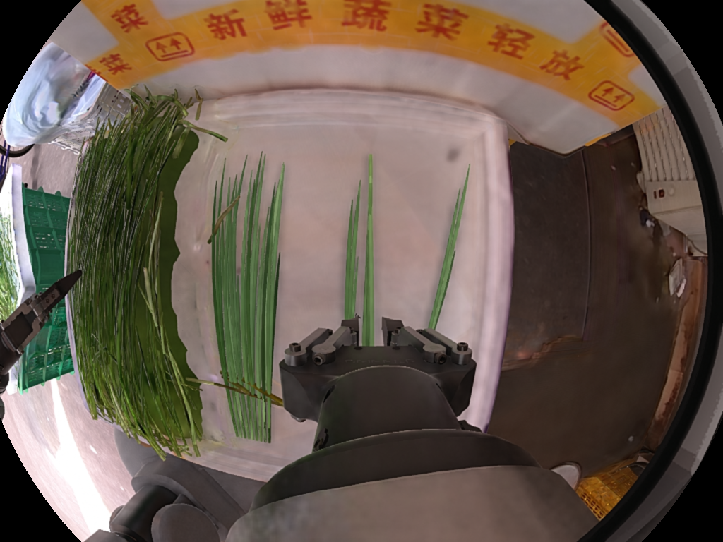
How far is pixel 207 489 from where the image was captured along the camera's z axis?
1.174 feet

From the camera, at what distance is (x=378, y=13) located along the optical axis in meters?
0.127

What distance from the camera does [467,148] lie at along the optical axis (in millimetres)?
259

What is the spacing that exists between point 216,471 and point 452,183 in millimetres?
653

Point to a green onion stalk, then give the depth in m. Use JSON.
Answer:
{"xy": [368, 322], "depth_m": 0.257}

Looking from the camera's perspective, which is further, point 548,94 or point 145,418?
point 145,418

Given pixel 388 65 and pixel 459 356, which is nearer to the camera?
pixel 459 356

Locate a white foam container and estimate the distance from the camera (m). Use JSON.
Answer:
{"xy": [333, 169], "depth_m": 0.257}

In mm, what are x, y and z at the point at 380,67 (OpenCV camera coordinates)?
(17, -181, 191)

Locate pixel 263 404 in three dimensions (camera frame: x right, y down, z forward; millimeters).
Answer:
(-107, 146, 256)

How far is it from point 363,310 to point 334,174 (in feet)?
0.454

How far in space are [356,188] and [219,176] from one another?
0.501 ft

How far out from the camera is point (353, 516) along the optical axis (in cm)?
2.2

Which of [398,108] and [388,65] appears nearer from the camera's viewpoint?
[388,65]

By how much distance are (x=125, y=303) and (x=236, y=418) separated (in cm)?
18.1

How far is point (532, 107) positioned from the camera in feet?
0.655

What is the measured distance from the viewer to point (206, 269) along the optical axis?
0.842 feet

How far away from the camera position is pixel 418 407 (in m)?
0.063

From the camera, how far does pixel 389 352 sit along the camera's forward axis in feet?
0.430
